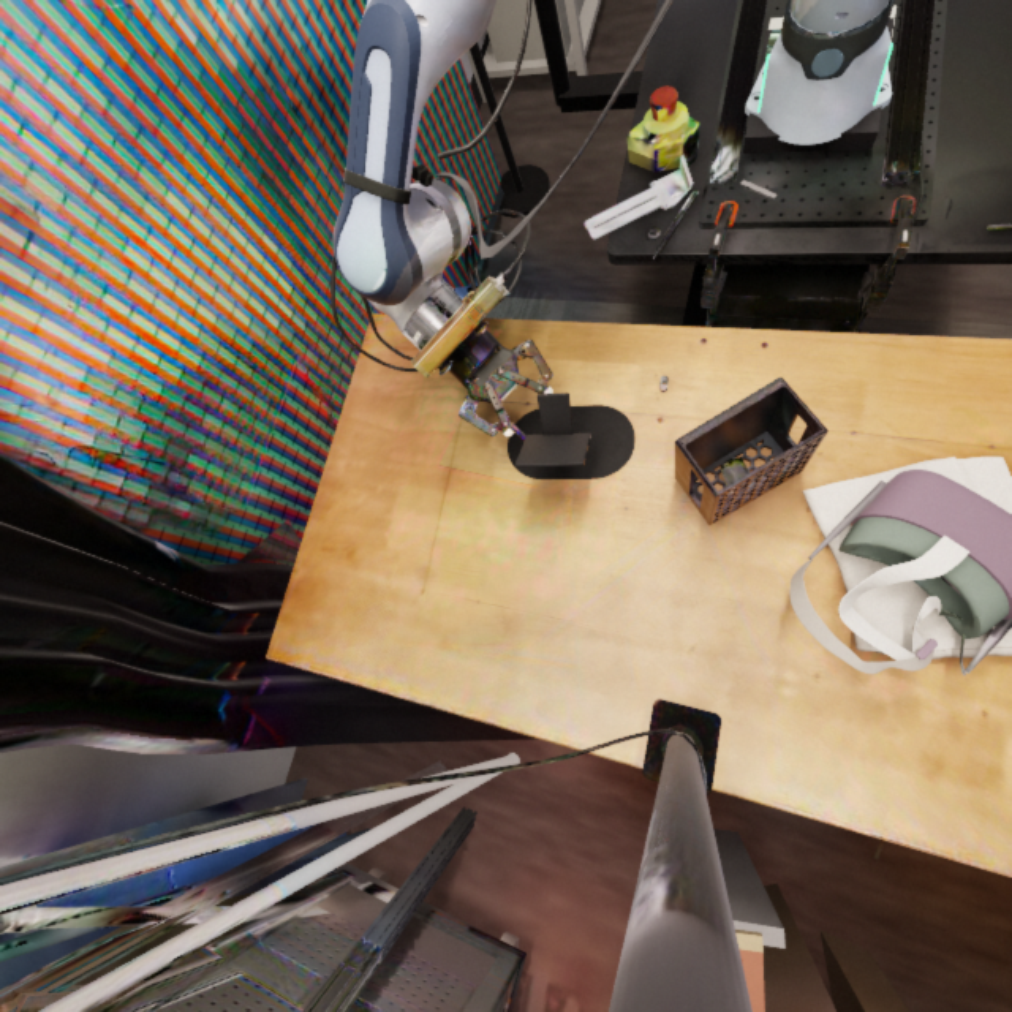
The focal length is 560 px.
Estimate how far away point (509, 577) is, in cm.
78.2
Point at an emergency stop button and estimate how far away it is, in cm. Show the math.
Position in the image: (677, 138)
Opposite edges: (643, 120), (697, 153)
Span in the image = sqrt((697 - 643)**2 + (153 - 120)**2) = 63 px
Physical span ~ 9.9 cm
Depth = focal length * physical span / span in the image = 560 * 9.9 / 63 = 88.0 cm
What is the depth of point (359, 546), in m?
0.863
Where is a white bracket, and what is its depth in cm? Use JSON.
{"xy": [671, 184], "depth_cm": 90.2}
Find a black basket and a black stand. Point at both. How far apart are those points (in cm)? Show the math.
Black basket: at (772, 415), depth ~ 68.3 cm
Black stand: at (582, 446), depth ~ 68.4 cm
Offset across the image ~ 23.3 cm
Depth offset = 68.4 - 68.3 = 0.1 cm
Distance = sqrt(offset across the image**2 + depth offset**2) = sqrt(23.3**2 + 0.1**2) = 23.3 cm
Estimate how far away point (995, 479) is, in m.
0.646
